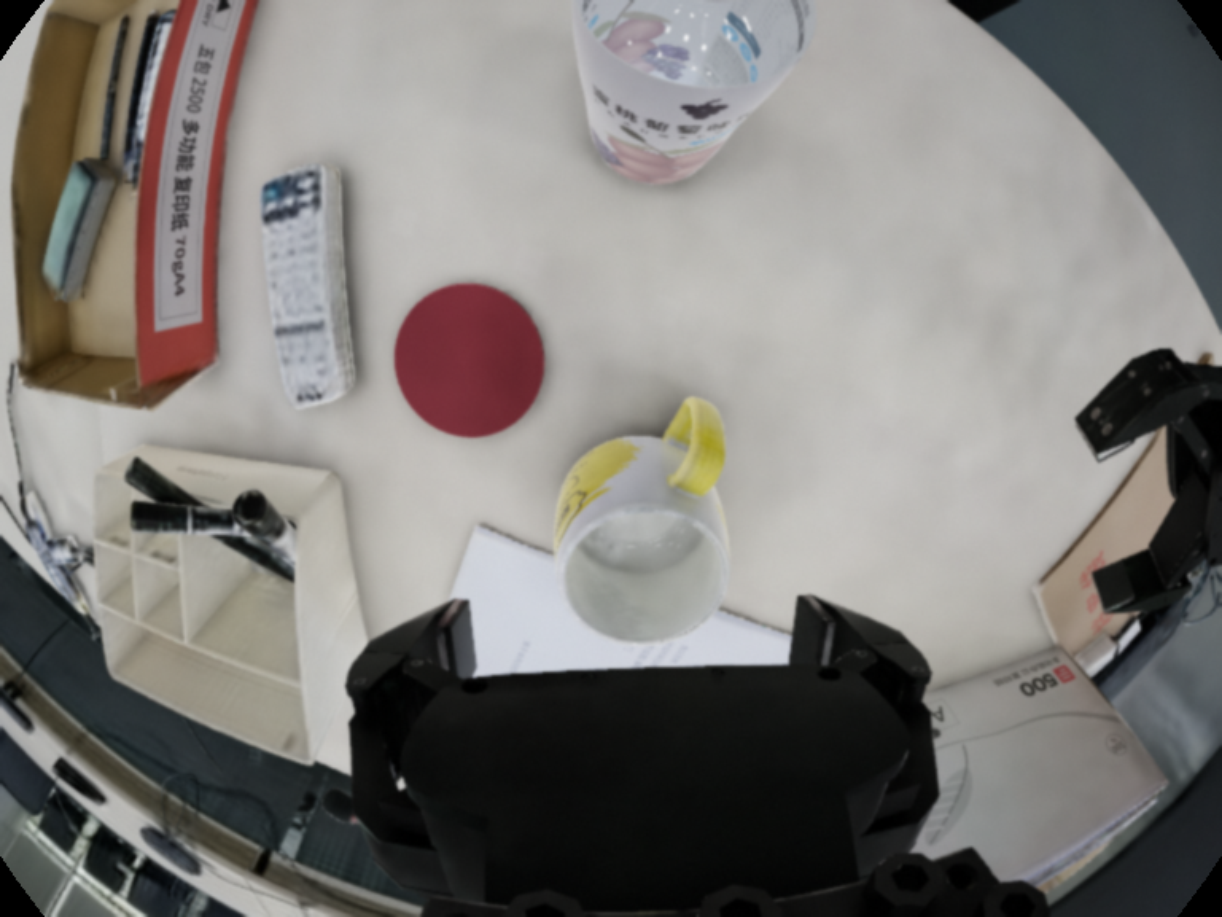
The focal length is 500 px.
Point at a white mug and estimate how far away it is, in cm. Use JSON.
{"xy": [675, 567], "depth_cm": 30.4}
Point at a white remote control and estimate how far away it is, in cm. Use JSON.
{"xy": [314, 379], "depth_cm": 25.5}
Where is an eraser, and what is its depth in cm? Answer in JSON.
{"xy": [88, 239], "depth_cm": 21.4}
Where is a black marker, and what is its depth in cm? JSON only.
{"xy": [136, 470], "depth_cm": 19.9}
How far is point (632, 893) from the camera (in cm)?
4.2
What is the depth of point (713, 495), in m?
0.253
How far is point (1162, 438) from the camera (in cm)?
28.1
